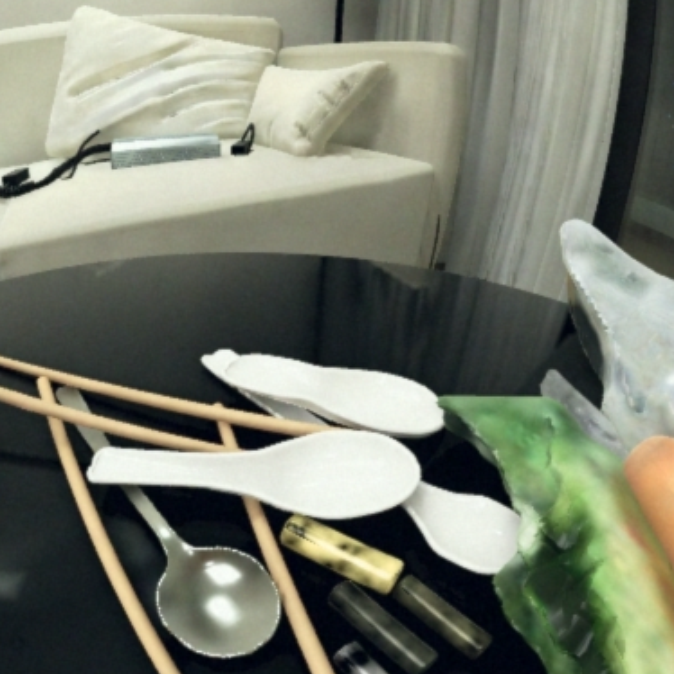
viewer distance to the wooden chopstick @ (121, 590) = 13 cm
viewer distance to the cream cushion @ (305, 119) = 82 cm
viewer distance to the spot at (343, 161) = 82 cm
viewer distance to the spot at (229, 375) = 24 cm
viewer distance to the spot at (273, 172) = 75 cm
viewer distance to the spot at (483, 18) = 107 cm
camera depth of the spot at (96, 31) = 81 cm
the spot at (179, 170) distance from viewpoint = 77 cm
